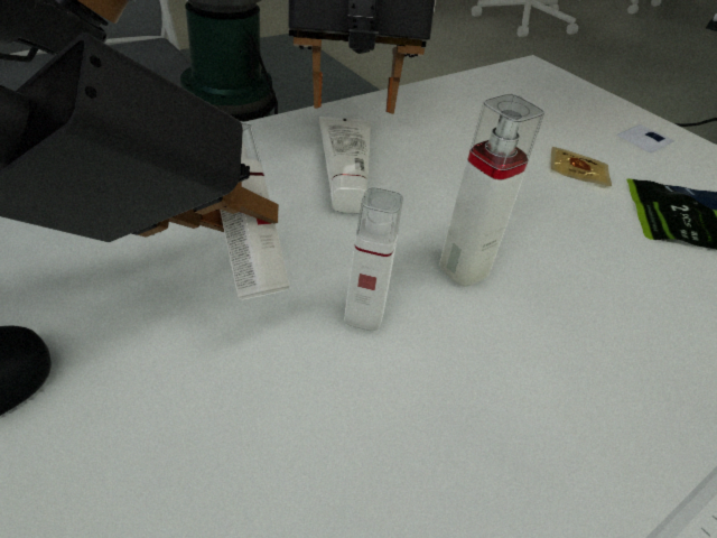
Operator: How distant is the white squeeze tube at (344, 149) from point (277, 522)? Roughly is fine. Say it as you would aloud.
Robot: Thirty-eight centimetres.
Operator: Please tell me the depth of the white cosmetic bottle at (252, 258) as seen from the camera. Roughly is fine. Say it as you would aloud.
Robot: Thirty-seven centimetres.
Operator: Distance between point (484, 418) and the face mask packet at (697, 224) please
Roughly is fine. Say it as you would aloud.
Robot: Thirty-seven centimetres.
Operator: Answer this for the image: the white squeeze tube at (344, 149) closer to the camera than point (558, 336)?
Robot: No.
Operator: Work out how far the gold sachet at (566, 160) is from the camera's viewpoint. Roughly is fine. Say it as you would aloud.
Robot: Sixty-eight centimetres.
